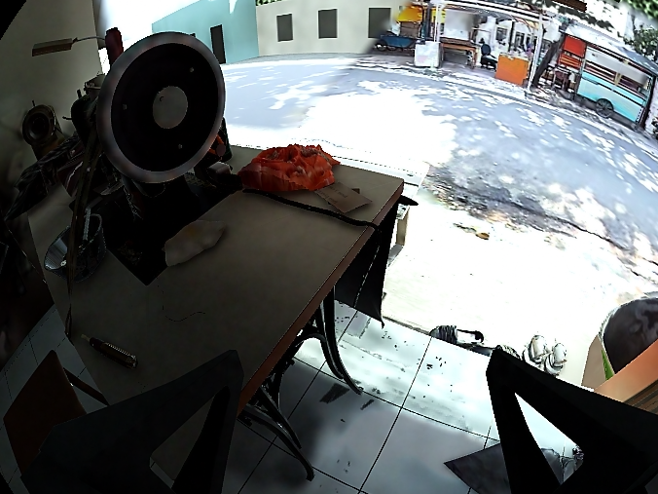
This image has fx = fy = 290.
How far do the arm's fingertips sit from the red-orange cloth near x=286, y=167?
292 mm
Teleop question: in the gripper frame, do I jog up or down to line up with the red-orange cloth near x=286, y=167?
up
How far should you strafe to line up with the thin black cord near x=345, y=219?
19 mm left
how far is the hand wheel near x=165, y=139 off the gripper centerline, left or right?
182 mm left
